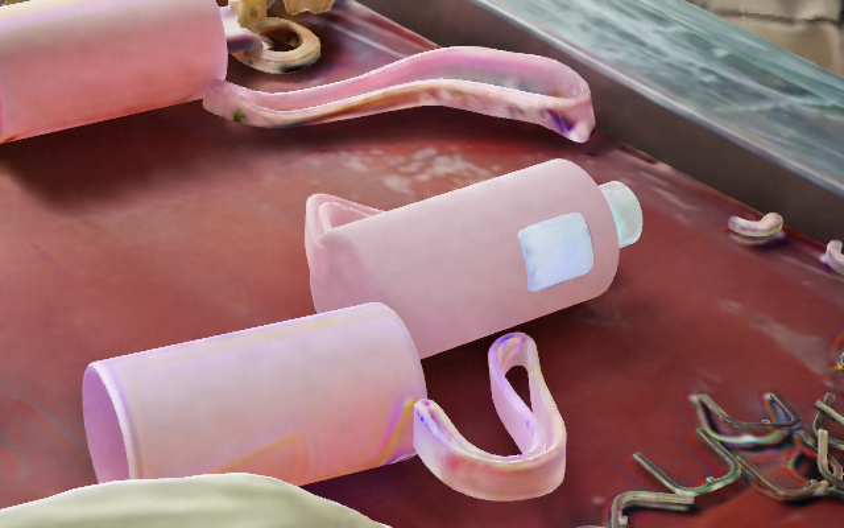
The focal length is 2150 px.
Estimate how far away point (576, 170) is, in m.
0.458
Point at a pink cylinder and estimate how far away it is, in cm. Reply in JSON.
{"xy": [340, 423], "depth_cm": 39.9}
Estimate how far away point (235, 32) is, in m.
0.543
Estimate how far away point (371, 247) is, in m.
0.429
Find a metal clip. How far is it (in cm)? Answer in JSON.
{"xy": [733, 463], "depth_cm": 42.7}
